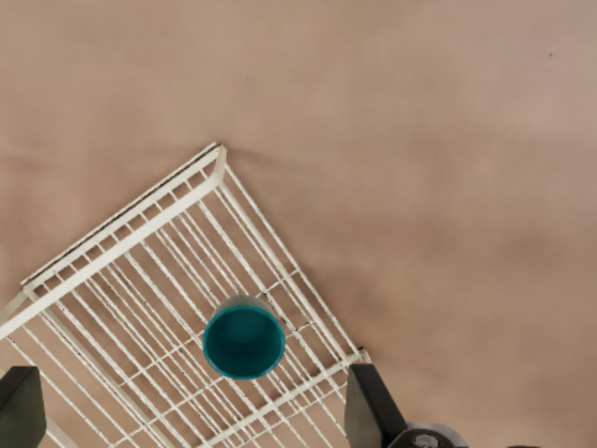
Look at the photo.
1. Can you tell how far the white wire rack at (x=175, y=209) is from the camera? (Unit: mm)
Looks like 409 mm.
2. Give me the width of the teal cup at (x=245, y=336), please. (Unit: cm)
Something like 6.4 cm.
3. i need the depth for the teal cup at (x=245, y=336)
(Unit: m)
Depth: 0.469 m.
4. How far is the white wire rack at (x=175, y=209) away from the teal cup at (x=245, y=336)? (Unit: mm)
roughly 128 mm
